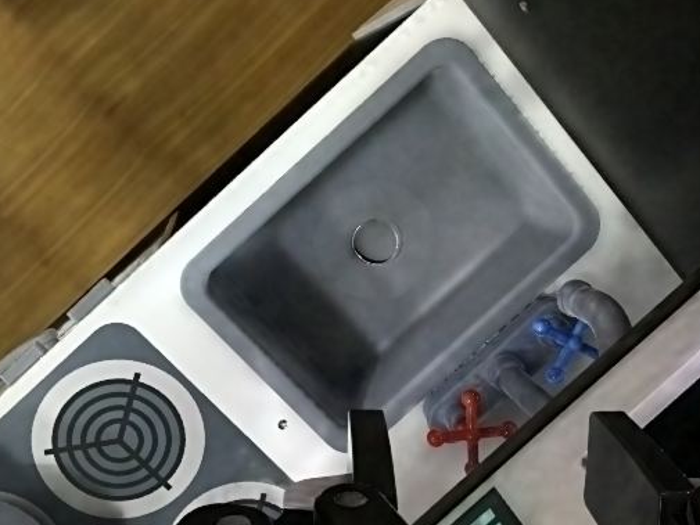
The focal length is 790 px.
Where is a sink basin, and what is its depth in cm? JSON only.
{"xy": [334, 327], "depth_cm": 62.8}
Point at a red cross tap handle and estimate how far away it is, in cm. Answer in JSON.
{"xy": [470, 399], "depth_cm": 51.4}
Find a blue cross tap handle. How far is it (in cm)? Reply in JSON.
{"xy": [557, 335], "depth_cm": 51.5}
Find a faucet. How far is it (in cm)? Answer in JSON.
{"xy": [606, 309], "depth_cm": 42.1}
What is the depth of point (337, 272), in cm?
61.8
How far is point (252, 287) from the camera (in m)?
0.61
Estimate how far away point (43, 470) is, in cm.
55.0
